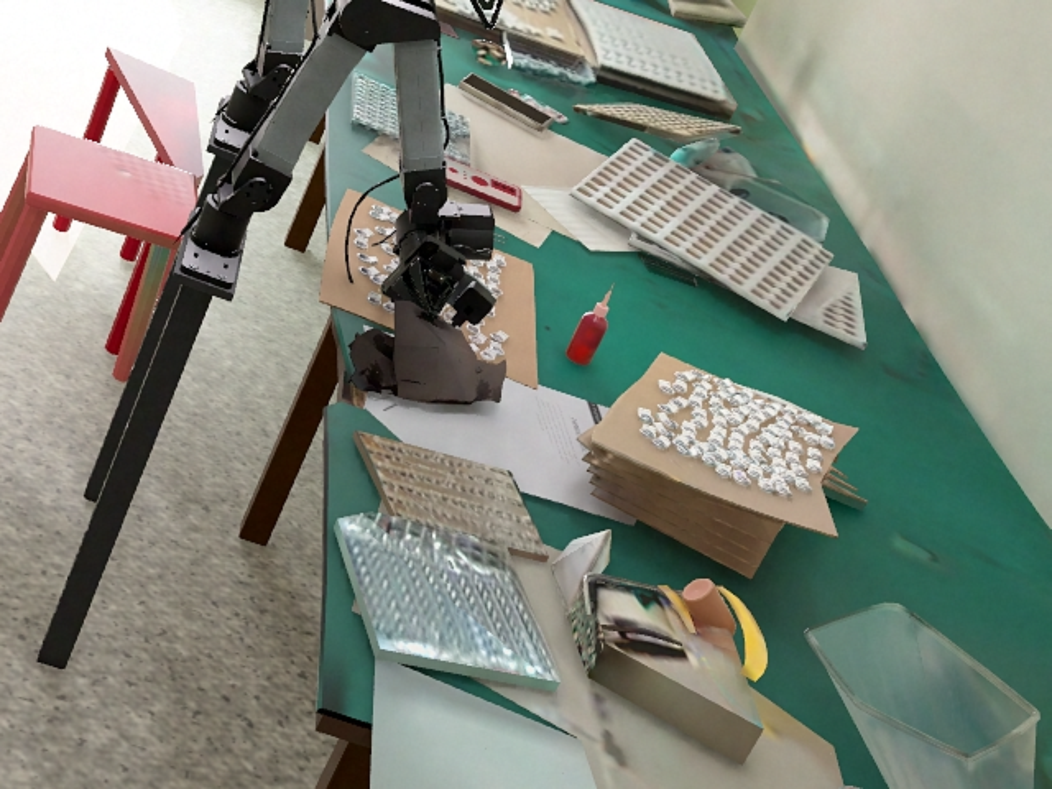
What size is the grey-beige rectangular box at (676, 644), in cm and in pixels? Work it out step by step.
Physical size ≈ 20.2 cm
Edges: (581, 590), (749, 686)
Apparent size = √((749 - 581)² + (686 - 590)²) = 193 px
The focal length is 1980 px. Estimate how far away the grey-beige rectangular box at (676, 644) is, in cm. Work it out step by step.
Depth = focal length · physical size / apparent size = 1980 · 20.2 / 193 = 207.2 cm
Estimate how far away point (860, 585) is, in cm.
253.4
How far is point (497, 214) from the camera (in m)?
3.120
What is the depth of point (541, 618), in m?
2.131
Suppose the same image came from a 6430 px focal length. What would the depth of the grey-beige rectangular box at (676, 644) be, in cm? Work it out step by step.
Depth = focal length · physical size / apparent size = 6430 · 20.2 / 193 = 673.0 cm
